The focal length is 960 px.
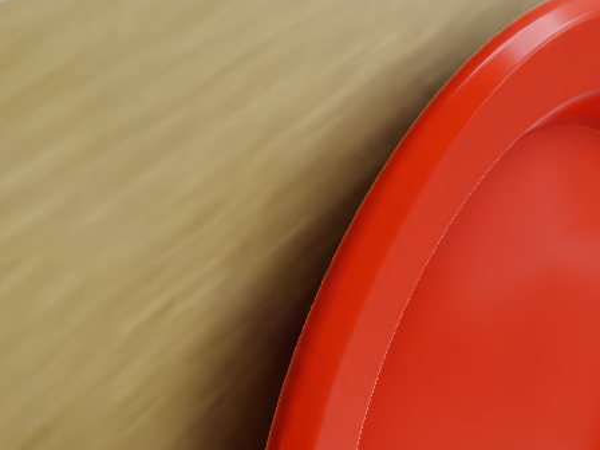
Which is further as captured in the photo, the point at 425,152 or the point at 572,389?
the point at 572,389

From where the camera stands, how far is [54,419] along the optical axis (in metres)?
0.099

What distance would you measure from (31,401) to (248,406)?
0.030m

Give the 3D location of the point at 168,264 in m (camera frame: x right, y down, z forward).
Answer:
(-0.014, 0.004, 0.105)

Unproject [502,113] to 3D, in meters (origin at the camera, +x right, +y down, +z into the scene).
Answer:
(0.025, -0.014, 0.117)

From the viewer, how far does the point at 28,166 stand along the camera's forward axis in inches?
3.59

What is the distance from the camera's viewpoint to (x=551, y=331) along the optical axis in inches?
6.41

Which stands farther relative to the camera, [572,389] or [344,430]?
[572,389]

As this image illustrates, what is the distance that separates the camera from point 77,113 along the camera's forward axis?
0.306 feet

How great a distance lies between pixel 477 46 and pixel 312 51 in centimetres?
3.3

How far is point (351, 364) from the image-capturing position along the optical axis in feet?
0.352

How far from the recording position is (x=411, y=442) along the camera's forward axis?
14.0 centimetres

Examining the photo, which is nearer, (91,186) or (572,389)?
(91,186)

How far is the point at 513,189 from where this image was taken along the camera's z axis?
0.143 meters

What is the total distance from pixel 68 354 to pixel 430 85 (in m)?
0.060

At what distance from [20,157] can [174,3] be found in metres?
0.022

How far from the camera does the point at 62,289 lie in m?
0.097
